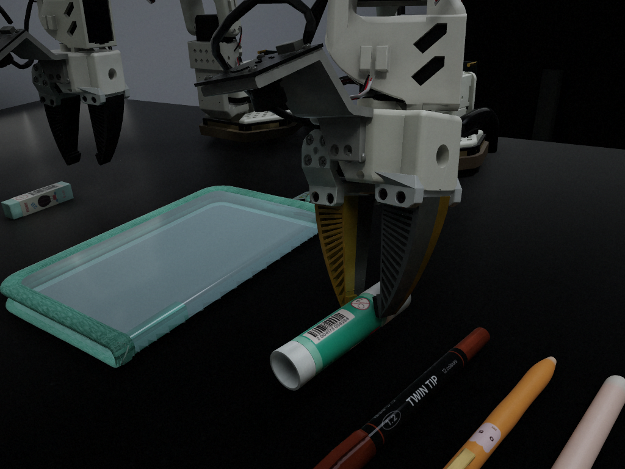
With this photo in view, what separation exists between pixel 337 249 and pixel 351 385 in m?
0.07

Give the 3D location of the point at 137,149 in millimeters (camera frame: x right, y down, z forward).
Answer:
(-210, -102, 676)

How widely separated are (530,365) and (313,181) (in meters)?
0.14

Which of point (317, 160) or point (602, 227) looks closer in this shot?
point (317, 160)

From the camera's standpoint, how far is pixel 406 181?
23.7cm

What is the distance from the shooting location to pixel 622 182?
502 mm

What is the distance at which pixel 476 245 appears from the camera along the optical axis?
15.97 inches

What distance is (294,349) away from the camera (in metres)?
0.24

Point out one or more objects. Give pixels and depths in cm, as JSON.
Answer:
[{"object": "marker", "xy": [400, 408], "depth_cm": 24.6}, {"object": "teal pouch", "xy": [75, 285], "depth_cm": 34.9}, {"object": "white eraser", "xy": [61, 191], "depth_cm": 52.3}, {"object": "yellow pen", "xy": [502, 415], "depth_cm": 24.0}]

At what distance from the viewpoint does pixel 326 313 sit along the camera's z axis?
0.34 meters

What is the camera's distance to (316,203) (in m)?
0.28

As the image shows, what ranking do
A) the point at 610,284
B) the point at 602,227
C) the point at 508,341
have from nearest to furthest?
1. the point at 508,341
2. the point at 610,284
3. the point at 602,227

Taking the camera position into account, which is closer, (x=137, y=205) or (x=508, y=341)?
(x=508, y=341)

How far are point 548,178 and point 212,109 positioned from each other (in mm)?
360

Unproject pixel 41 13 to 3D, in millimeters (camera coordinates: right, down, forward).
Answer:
(-223, -182, 464)

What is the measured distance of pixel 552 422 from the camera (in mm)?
249

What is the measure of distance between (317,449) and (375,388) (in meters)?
0.05

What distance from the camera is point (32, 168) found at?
0.63m
